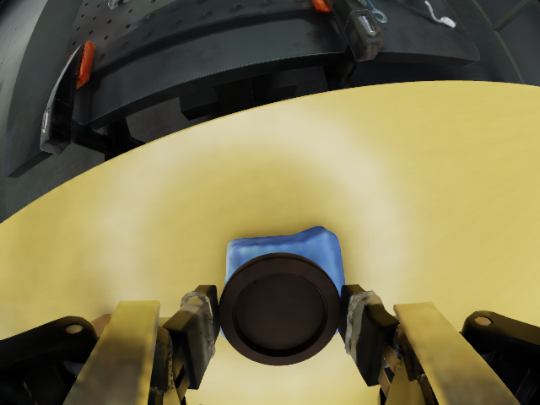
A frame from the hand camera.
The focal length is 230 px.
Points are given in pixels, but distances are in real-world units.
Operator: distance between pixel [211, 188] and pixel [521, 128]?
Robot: Approximately 0.285 metres.
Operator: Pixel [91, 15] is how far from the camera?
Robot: Approximately 0.142 metres.
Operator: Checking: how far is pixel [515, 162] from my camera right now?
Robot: Approximately 0.121 metres.
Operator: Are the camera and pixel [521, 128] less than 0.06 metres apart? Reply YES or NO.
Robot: NO.
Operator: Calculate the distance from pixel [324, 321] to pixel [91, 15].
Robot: Approximately 0.344 metres.
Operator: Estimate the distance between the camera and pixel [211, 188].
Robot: Approximately 0.122 metres.
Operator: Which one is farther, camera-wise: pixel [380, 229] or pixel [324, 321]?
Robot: Pixel [380, 229].
